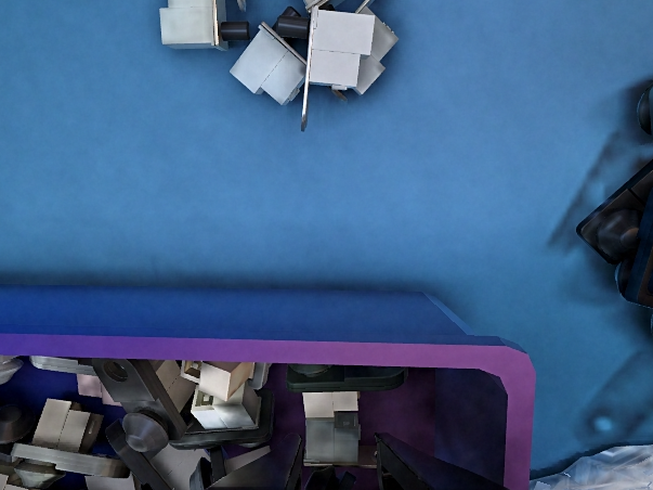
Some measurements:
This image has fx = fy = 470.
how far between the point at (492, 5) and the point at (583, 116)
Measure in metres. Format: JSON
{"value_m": 0.051}

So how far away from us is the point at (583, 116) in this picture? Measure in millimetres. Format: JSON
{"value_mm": 169}

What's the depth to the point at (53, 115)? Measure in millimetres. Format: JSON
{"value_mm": 175}

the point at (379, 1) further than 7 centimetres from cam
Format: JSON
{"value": true}

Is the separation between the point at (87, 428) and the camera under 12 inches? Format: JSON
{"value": true}

